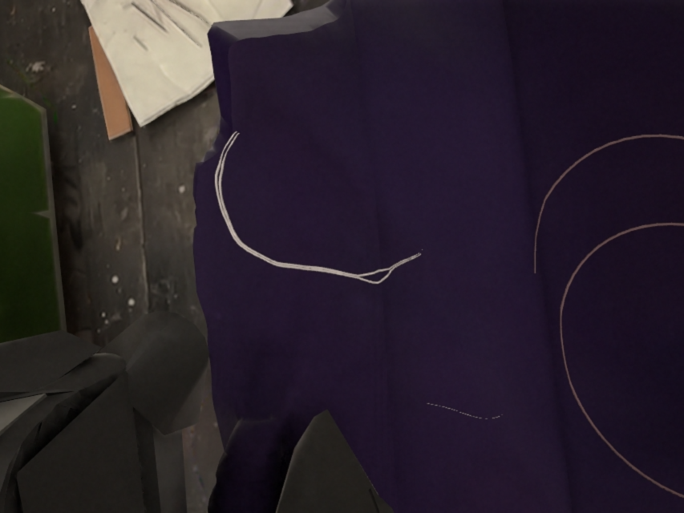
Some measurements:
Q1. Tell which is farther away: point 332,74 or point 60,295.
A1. It's point 60,295.

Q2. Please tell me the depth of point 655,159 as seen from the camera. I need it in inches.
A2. The depth is 5.5 in.

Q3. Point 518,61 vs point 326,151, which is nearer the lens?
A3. Point 326,151 is the nearer one.

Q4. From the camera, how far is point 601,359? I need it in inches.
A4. Point 601,359 sits about 5.5 in away.

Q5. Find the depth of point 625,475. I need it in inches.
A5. Roughly 5.3 in from the viewpoint.

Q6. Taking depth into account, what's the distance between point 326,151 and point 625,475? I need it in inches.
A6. About 3.8 in apart.

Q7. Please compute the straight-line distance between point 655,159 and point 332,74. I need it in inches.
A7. About 3.0 in, straight-line.

